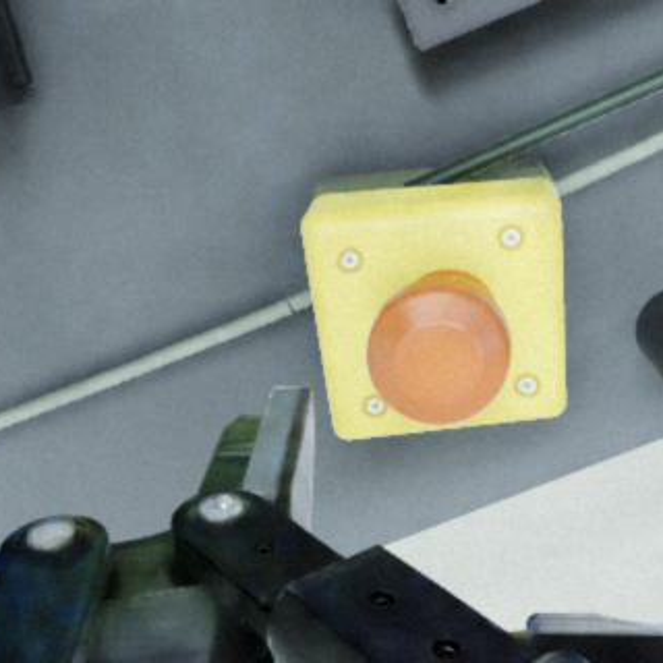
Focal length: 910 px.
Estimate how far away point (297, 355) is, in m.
0.325
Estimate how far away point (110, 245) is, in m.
0.309
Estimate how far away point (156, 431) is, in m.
0.334
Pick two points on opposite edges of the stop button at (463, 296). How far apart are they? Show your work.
Physical span ≈ 7.2 cm
Edge pixels: (315, 310), (563, 288)
Span in pixels = √((563 - 315)² + (310 - 288)²) = 249 px
